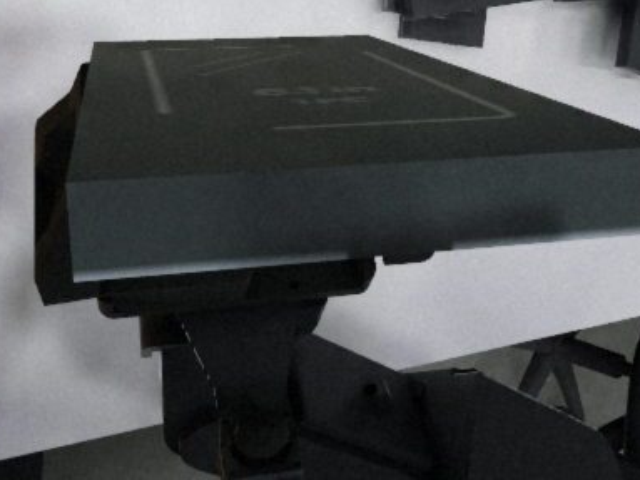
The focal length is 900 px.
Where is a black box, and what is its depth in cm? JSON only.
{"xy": [176, 189], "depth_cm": 12.2}
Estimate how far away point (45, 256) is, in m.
0.284
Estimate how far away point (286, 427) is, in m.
0.297
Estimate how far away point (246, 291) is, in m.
0.332
